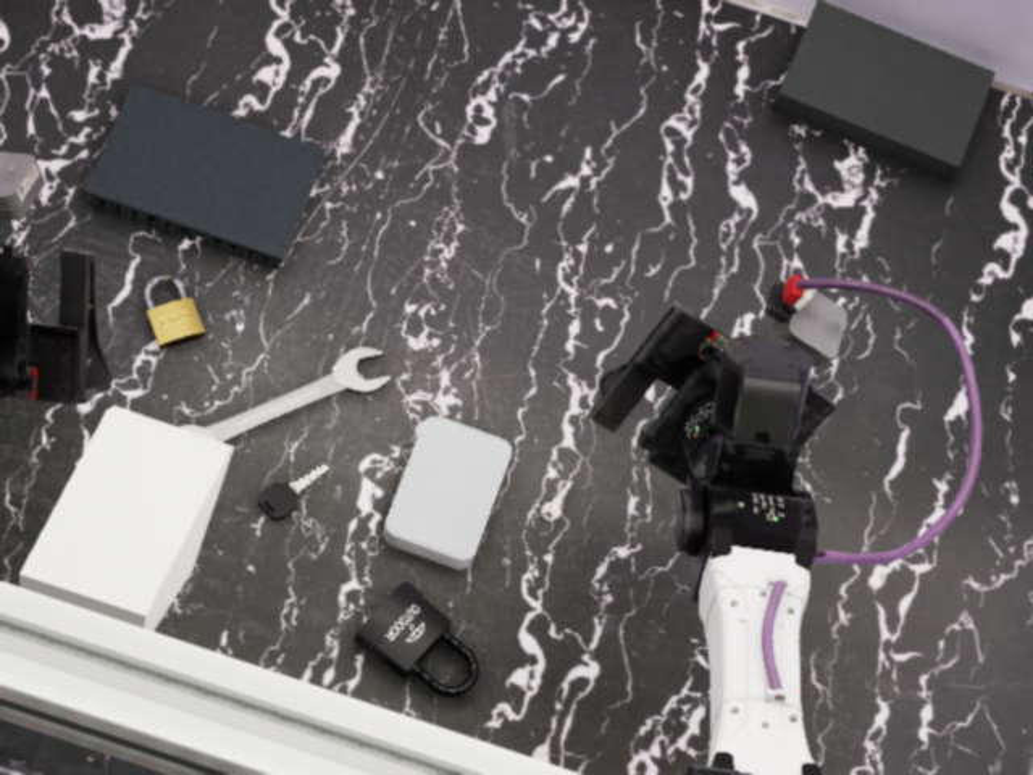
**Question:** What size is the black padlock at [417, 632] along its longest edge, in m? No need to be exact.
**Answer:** About 0.1 m

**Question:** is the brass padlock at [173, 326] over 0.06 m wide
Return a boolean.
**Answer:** False

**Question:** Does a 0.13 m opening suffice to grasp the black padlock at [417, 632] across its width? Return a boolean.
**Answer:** True

